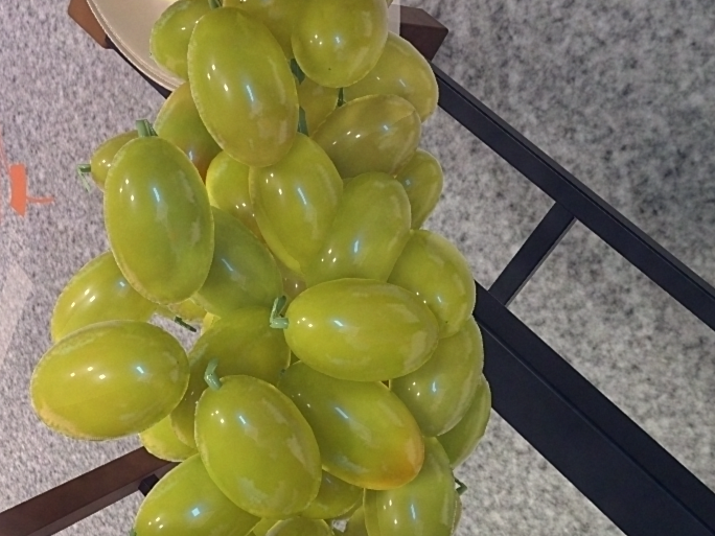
Prompt: How far off is the point at (278, 22) from whoever took this picture? Write numbers in words.
Response: sixteen centimetres

Prompt: What distance is the point at (205, 387) from the camera at? Write numbers in words.
Response: fifteen centimetres

Prompt: Depth estimate for the point at (370, 444), please. Write numbers in words.
Response: fifteen centimetres

Prompt: Report the depth value at the point at (153, 153). Write numbers in words.
Response: fifteen centimetres

